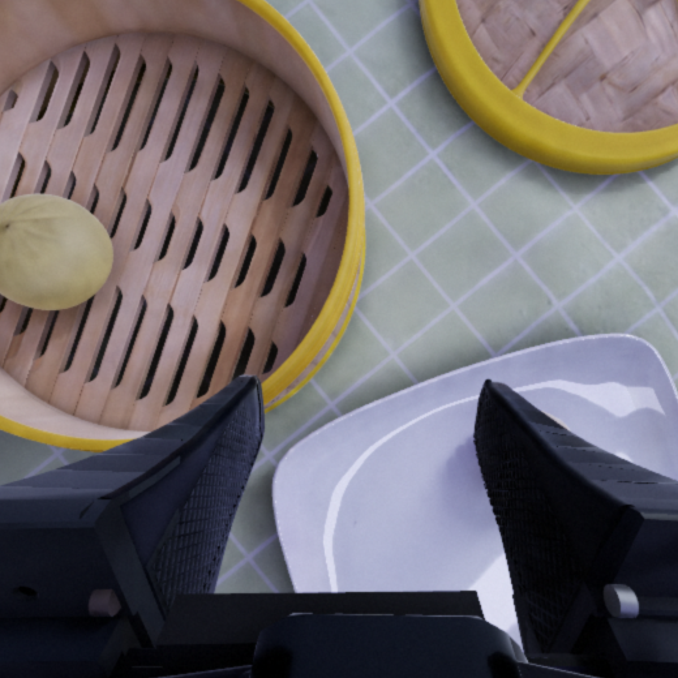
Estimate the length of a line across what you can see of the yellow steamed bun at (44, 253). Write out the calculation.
Real size ≈ 5.1 cm
Endpoints: (44, 194), (44, 309)
Size in the image = 309 − 194 = 115 px
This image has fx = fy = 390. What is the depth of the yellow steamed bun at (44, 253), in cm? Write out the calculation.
Distance from the camera = focal length × real size ÷ size in the image = 390 × 5.1 ÷ 115 = 17.3 cm
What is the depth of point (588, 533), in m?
0.061
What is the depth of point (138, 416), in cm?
20.2
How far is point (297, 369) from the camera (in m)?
0.170
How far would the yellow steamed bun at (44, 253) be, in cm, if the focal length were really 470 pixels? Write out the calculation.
Distance from the camera = focal length × real size ÷ size in the image = 470 × 5.1 ÷ 115 = 20.8 cm
